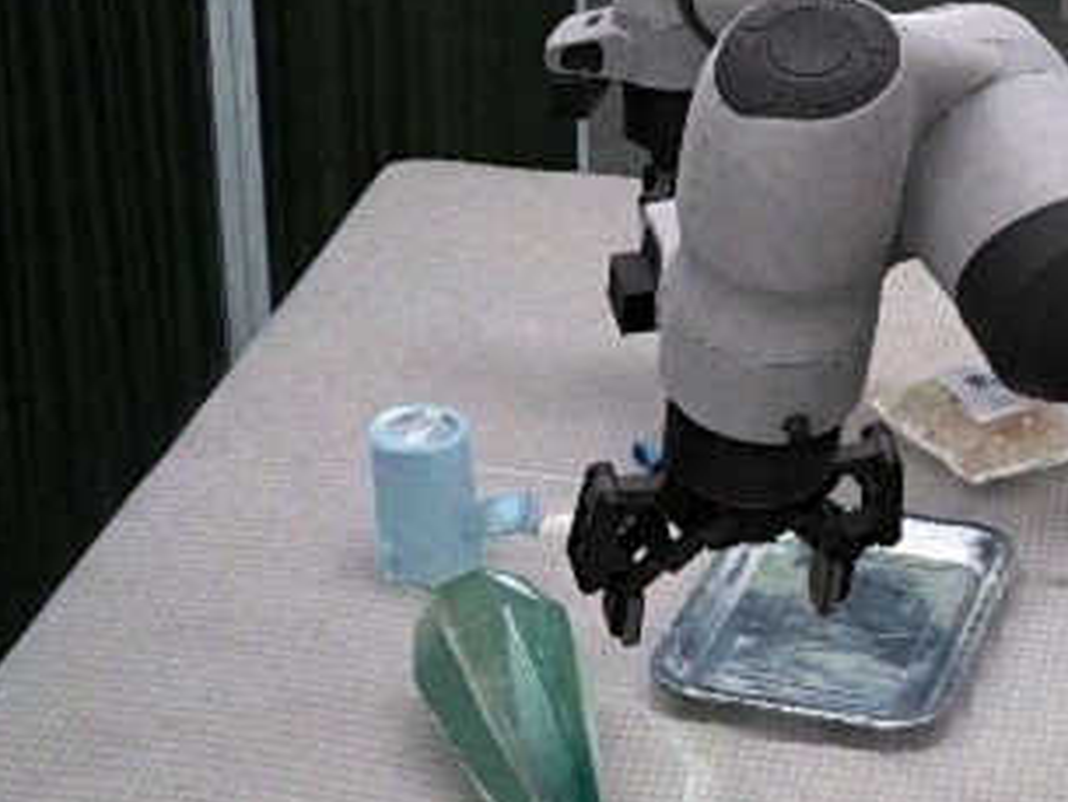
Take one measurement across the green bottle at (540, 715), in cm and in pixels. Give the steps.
Actual span ≈ 8.9 cm
Opposite edges: (459, 756), (591, 690)
Span in the image = sqrt((591 - 459)^2 + (756 - 690)^2) = 148 px
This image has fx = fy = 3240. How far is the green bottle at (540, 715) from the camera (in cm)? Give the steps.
Distance from the camera = focal length * actual span / span in the image = 3240 * 8.9 / 148 = 194.8 cm
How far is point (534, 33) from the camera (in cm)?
332.0
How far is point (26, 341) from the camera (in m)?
2.743
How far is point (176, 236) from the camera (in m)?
2.908
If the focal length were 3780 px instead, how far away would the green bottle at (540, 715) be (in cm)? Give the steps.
Distance from the camera = focal length * actual span / span in the image = 3780 * 8.9 / 148 = 227.3 cm
